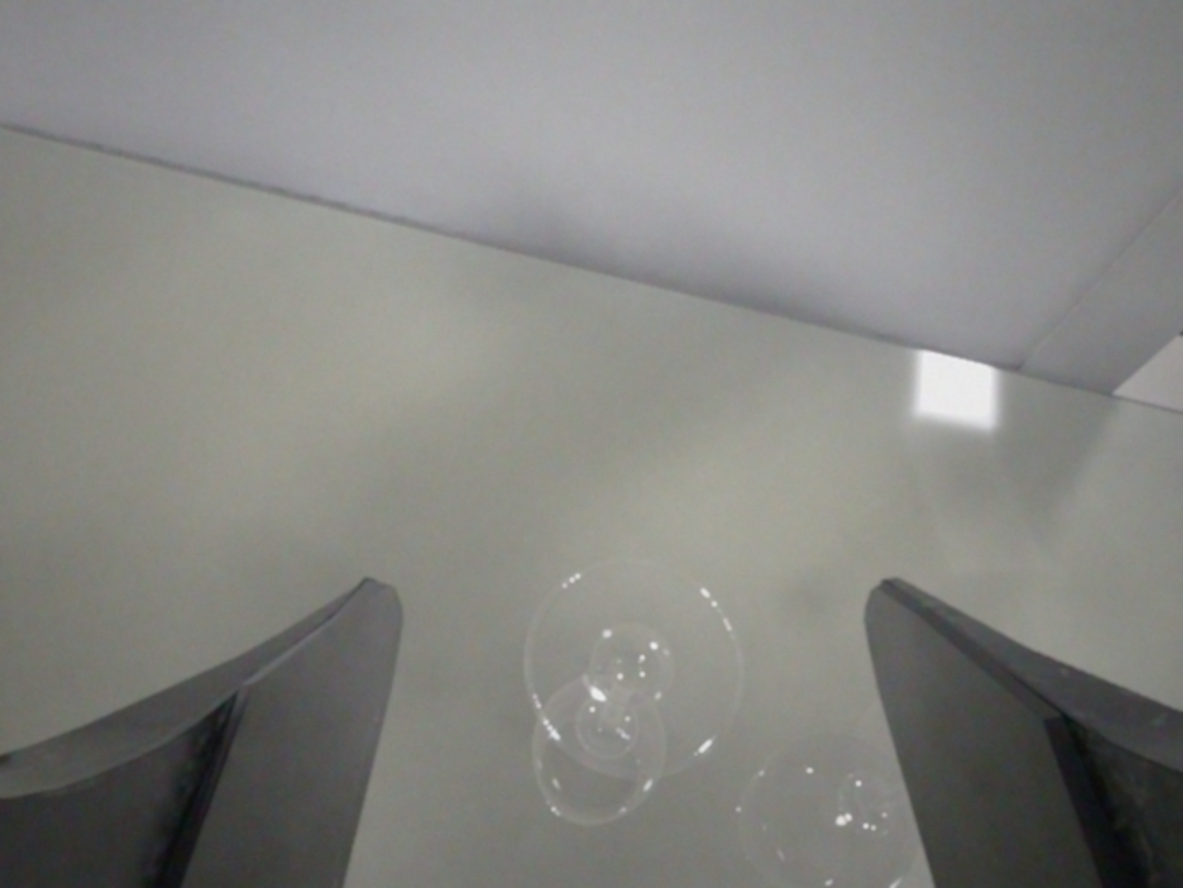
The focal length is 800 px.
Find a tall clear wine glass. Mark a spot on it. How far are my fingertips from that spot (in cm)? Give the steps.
Where the fingertips would meet: at (625, 575), depth ≈ 14.1 cm
Tall clear wine glass: at (670, 655), depth ≈ 21.0 cm
Ahead = object depth − fingertip depth = 21.0 − 14.1 = 6.9 cm
Right of the fingertips ≈ 1.5 cm
Down from the fingertips ≈ 3.2 cm
Total distance = √(ahead² + right² + down²) = √(6.9² + 1.5² + 3.2²) = 7.8 cm
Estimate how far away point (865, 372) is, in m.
0.49
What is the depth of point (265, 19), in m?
0.44
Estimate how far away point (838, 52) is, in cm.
38.0
